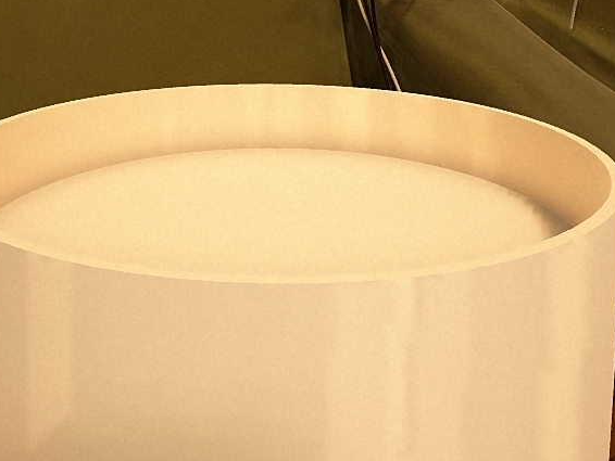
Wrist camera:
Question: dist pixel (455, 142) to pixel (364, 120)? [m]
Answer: 0.011 meters.

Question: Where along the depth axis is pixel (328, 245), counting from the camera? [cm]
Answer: 5.7 centimeters.

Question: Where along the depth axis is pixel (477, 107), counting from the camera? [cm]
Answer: 7.2 centimeters.

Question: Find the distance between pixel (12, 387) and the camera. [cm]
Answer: 3.9 centimeters.

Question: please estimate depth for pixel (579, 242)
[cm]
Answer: 4.0 centimeters.

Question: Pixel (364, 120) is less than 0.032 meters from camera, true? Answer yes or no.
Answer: No.

